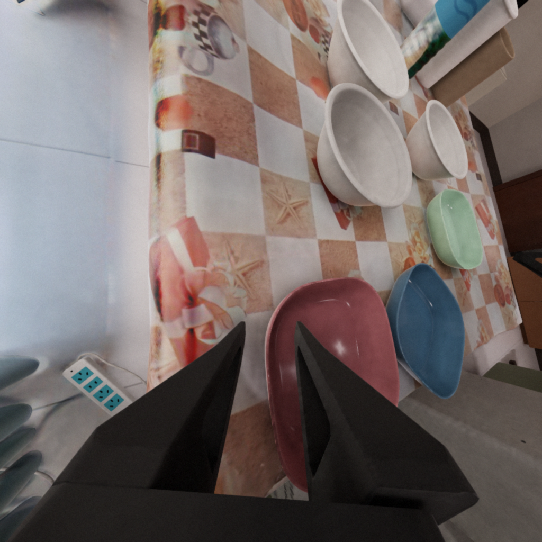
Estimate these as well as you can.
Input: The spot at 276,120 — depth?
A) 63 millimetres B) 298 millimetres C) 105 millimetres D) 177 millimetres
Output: D) 177 millimetres
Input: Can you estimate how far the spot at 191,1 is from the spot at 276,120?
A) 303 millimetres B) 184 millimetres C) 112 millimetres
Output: C) 112 millimetres
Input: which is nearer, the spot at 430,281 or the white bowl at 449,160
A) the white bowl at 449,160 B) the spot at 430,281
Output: B) the spot at 430,281
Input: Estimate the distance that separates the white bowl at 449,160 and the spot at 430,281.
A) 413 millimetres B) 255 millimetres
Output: B) 255 millimetres
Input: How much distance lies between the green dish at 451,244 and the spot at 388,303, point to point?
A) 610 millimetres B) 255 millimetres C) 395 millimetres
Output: B) 255 millimetres
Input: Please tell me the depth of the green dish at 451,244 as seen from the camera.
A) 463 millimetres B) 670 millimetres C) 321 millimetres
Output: C) 321 millimetres
